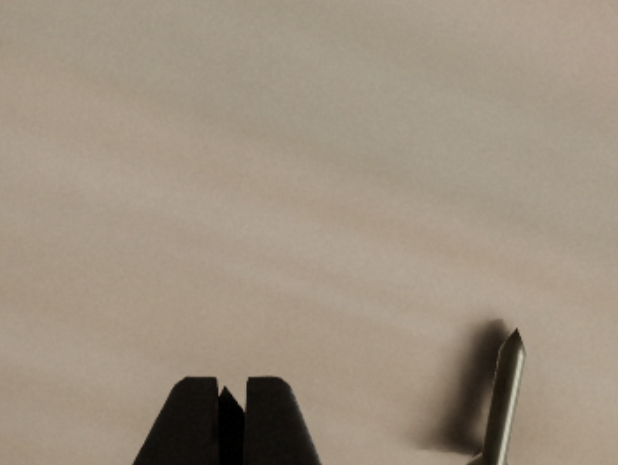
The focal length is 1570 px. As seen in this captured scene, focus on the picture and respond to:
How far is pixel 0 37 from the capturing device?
0.462 feet

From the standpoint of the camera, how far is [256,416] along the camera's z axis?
0.119 m

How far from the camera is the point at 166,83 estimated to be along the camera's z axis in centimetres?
14.4

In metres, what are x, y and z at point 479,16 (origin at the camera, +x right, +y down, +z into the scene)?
(0.015, -0.019, 0.141)

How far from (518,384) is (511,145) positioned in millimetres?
28

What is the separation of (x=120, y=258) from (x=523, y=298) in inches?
1.63

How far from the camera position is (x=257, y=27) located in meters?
0.141

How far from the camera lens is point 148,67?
0.470 feet

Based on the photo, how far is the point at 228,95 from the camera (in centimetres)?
14.5

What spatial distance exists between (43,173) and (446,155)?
39 millimetres

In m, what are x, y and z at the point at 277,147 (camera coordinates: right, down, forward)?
(-0.003, -0.008, 0.149)

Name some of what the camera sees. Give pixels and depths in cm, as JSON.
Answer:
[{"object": "small metal screw", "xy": [493, 460], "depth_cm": 16.8}]

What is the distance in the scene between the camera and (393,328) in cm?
16.3

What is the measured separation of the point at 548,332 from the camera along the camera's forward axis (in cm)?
16.4
